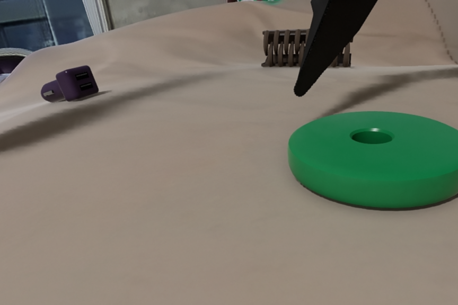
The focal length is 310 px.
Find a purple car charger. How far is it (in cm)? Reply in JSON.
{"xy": [81, 79], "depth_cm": 27.2}
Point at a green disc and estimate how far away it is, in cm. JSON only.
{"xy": [382, 164], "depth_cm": 7.7}
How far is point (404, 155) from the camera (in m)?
0.08
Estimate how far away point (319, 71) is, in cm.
12.5
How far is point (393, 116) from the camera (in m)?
0.10
